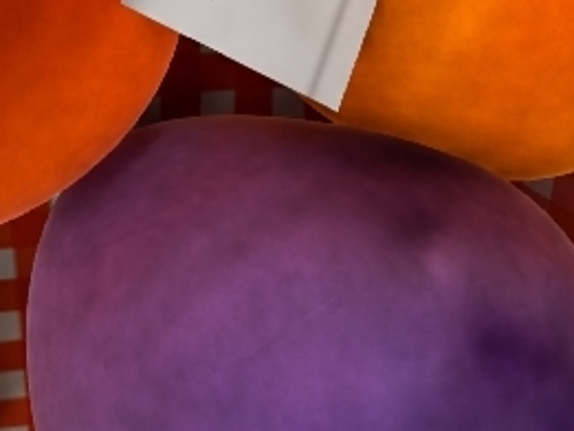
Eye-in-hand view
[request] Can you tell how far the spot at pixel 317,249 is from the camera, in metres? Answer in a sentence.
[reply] The spot at pixel 317,249 is at a depth of 0.085 metres.
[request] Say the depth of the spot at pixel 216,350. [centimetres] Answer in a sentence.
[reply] In this image, the depth of the spot at pixel 216,350 is roughly 8.2 centimetres.
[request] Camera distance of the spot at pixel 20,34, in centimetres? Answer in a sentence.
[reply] From where the picture was taken, the spot at pixel 20,34 is about 6.7 centimetres away.
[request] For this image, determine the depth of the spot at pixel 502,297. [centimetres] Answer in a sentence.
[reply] In this image, the depth of the spot at pixel 502,297 is roughly 8.7 centimetres.
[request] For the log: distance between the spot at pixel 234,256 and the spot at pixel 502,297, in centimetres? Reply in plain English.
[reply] Straight-line distance, the spot at pixel 234,256 to the spot at pixel 502,297: 2.4 centimetres.
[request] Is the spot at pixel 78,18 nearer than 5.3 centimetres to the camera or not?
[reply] no
